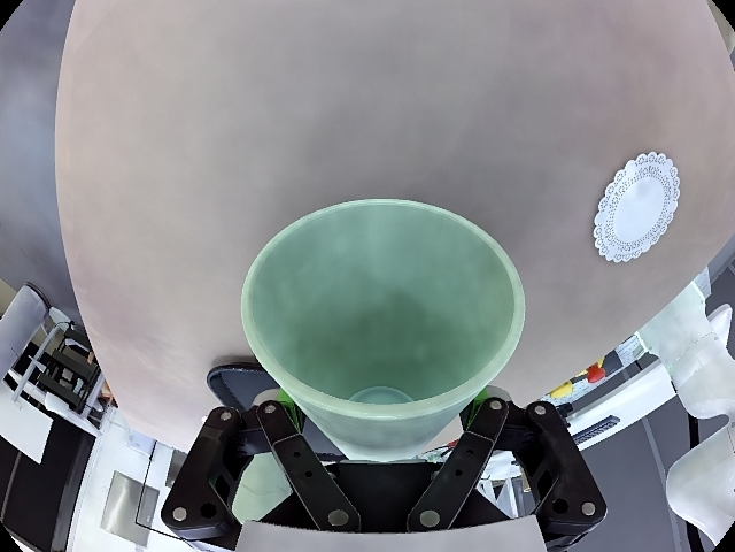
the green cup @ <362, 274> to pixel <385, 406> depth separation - 8.2cm
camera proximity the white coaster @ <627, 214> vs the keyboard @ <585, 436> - the white coaster
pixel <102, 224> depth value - 17.9cm
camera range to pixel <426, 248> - 12.9cm
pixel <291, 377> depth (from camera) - 6.8cm
